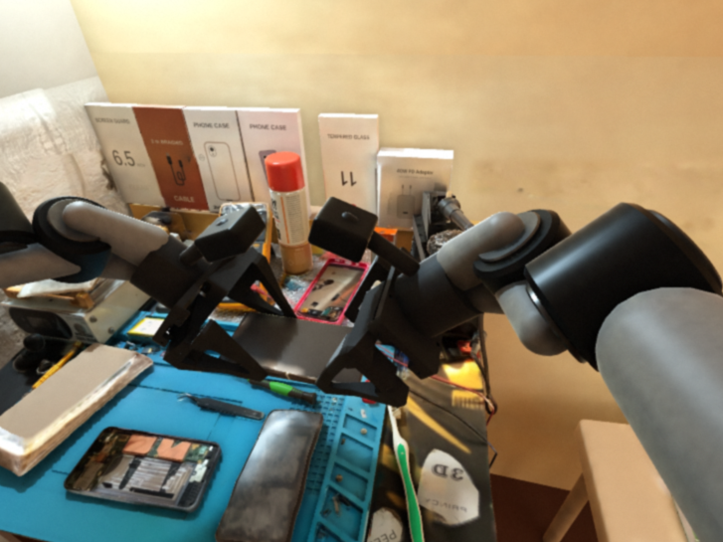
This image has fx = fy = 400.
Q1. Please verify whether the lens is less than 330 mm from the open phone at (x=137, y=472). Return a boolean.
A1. false

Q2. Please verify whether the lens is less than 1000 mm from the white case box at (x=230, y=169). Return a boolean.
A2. true

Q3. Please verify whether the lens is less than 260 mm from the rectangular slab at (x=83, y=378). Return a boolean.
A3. false

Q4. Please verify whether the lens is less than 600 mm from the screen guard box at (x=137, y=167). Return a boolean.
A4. false

